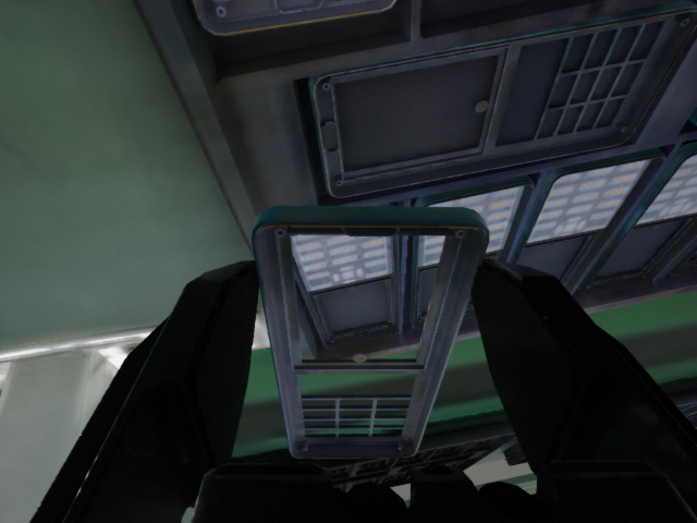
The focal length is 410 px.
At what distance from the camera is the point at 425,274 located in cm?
24.6

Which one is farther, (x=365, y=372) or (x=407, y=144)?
(x=407, y=144)

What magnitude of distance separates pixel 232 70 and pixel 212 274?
0.07m

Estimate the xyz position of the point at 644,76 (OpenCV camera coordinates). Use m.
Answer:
(0.113, -0.070, 0.155)

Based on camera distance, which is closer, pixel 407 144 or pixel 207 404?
pixel 207 404

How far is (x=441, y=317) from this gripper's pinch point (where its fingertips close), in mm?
30

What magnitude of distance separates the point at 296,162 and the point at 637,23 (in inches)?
4.92

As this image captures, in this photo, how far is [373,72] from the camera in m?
0.13

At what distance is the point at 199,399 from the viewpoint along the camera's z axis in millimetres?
60

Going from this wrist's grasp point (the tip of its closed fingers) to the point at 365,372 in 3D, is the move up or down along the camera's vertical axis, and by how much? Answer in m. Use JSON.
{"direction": "down", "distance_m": 0.036}

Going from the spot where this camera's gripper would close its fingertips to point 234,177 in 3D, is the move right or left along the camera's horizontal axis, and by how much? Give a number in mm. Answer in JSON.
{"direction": "left", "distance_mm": 44}

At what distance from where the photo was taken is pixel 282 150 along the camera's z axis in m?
0.14

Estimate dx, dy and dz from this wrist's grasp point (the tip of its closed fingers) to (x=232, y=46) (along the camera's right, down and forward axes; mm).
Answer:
(-39, -67, 11)

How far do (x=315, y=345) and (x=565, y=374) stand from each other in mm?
235

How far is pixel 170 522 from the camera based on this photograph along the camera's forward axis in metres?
0.06

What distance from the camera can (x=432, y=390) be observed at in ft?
0.47

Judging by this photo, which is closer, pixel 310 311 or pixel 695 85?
pixel 695 85

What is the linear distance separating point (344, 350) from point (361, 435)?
0.11 m

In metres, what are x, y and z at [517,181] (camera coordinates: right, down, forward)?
(0.076, -0.036, 0.184)

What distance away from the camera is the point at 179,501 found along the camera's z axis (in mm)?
67

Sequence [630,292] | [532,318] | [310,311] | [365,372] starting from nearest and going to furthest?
[532,318]
[365,372]
[310,311]
[630,292]

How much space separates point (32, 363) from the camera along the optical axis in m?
0.24

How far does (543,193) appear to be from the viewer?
0.19 metres

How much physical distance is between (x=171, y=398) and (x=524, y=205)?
0.18 metres

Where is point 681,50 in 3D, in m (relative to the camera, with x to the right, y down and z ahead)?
(0.115, -0.073, 0.141)

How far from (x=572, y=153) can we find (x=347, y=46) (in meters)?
0.11

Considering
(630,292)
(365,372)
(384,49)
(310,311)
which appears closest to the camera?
(384,49)
